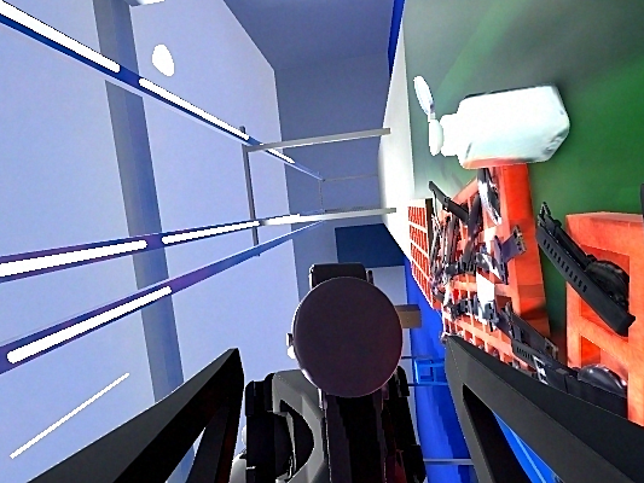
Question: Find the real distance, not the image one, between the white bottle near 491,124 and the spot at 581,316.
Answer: 184 millimetres

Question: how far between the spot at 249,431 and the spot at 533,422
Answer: 183 millimetres

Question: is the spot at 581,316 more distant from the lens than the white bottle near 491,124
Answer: No

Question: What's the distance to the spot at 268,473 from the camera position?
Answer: 198 millimetres

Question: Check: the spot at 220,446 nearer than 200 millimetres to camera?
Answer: Yes

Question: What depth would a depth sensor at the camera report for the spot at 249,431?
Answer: 207 millimetres

